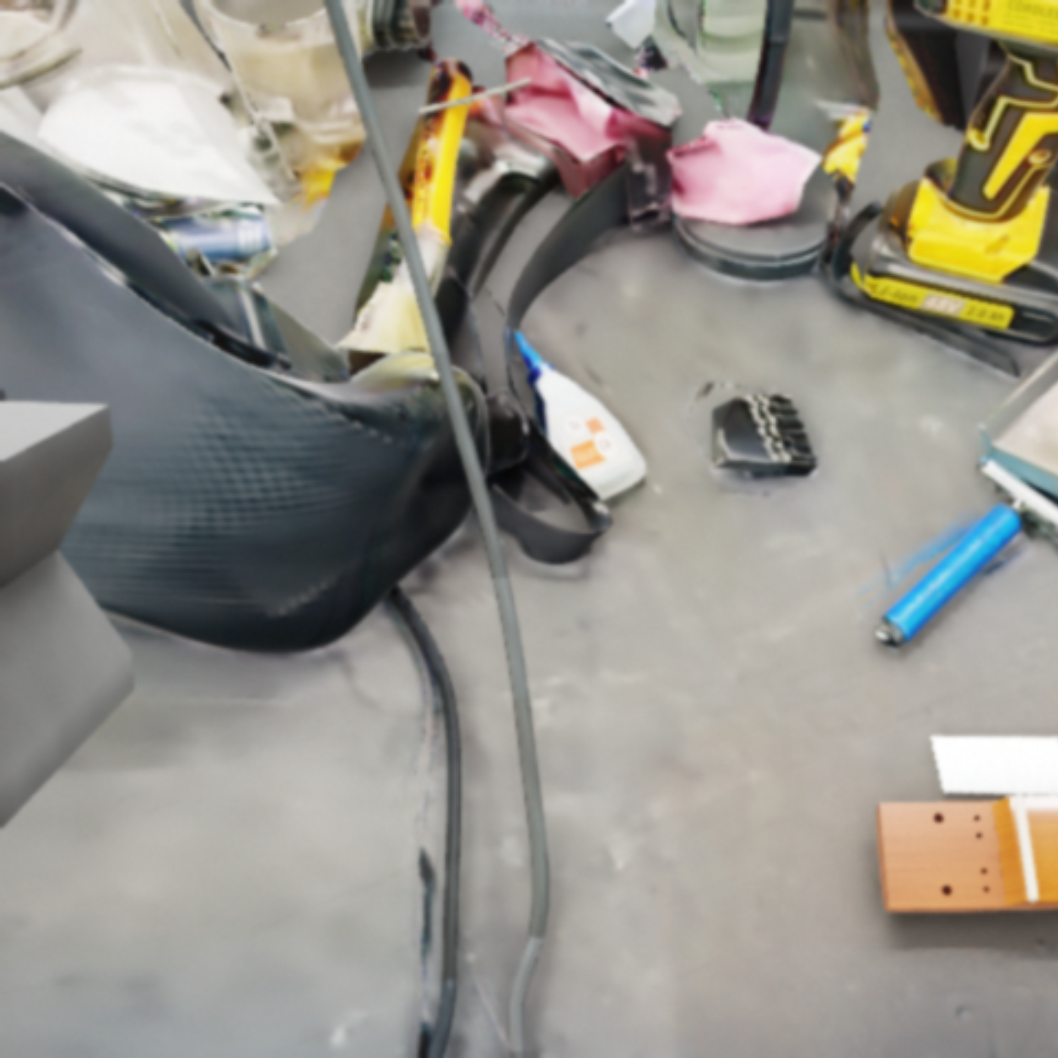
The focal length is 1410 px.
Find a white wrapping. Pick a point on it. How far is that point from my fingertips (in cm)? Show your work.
Where the fingertips would meet: at (665, 522), depth ≈ 11.1 cm
White wrapping: at (162, 157), depth ≈ 69.7 cm
Ahead = object depth − fingertip depth = 69.7 − 11.1 = 58.6 cm
Right of the fingertips ≈ -26.6 cm
Down from the fingertips ≈ -18.4 cm
Distance = √(ahead² + right² + down²) = √(58.6² + (-26.6)² + (-18.4)²) = 66.9 cm
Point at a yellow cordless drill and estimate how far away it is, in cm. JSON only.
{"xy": [968, 270], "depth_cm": 67.5}
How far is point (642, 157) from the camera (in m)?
0.70
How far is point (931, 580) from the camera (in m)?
0.61
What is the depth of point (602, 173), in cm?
71.3
